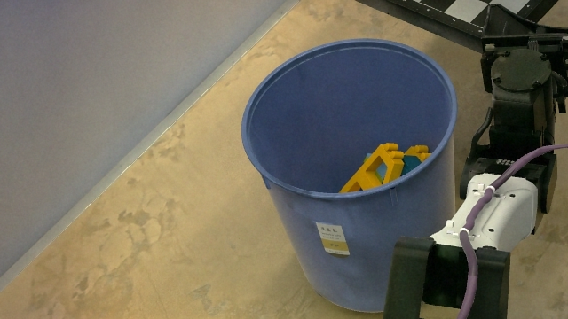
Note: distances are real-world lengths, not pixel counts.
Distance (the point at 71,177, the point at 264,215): 0.3 m
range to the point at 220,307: 1.5 m
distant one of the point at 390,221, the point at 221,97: The point at 221,97
